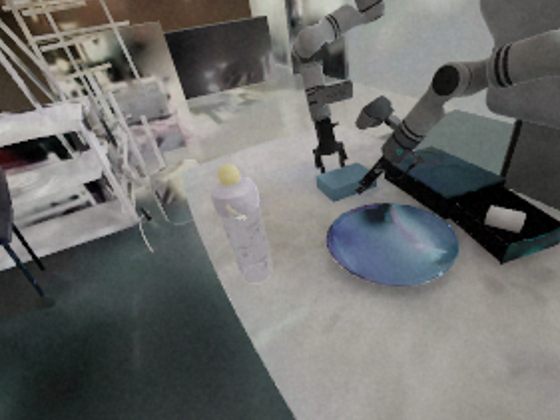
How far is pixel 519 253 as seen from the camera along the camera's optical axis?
1.735ft

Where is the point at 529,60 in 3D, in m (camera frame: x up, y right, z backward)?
(0.200, 0.341, -0.412)

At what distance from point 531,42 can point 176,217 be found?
6.787ft

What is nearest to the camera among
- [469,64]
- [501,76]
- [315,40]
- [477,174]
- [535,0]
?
[501,76]

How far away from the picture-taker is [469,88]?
508mm

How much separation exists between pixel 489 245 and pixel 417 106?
11.65 inches

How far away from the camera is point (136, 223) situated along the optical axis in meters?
2.29

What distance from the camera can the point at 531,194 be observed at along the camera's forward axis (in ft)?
2.66

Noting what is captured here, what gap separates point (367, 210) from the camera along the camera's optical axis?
709 mm

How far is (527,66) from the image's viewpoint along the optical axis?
0.42 m

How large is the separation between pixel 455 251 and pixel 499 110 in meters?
0.35

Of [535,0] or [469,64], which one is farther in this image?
[535,0]

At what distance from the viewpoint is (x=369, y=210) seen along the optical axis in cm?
70.9

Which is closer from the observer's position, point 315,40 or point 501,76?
point 501,76

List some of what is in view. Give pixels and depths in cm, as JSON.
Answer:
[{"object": "light blue block", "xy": [347, 182], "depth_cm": 79.3}, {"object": "blue round plate", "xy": [409, 253], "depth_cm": 58.7}]

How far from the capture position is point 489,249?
55.6cm

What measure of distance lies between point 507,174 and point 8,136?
238.8 cm

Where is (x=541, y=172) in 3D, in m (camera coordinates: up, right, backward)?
(0.091, 0.686, -0.770)
